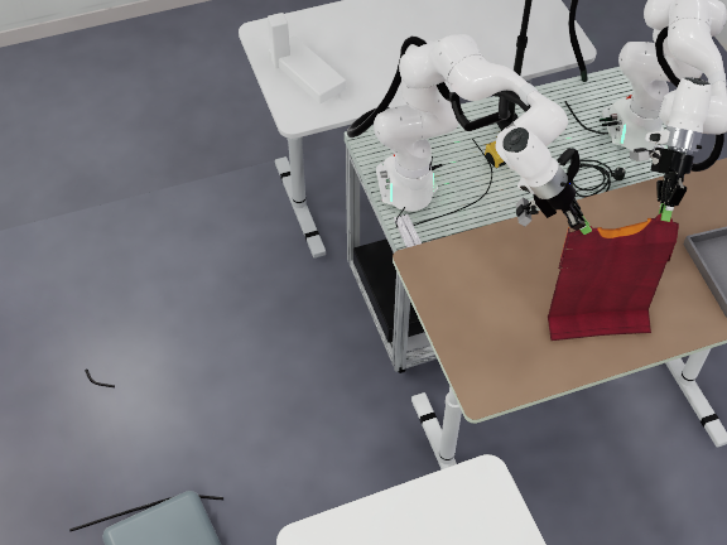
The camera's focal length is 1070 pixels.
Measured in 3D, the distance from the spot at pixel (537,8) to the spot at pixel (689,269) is 1.3 m.
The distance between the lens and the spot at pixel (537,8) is 4.0 m.
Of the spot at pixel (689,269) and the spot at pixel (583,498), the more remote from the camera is the spot at pixel (583,498).
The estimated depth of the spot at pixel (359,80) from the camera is 3.8 m.
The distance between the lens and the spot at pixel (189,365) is 4.0 m.
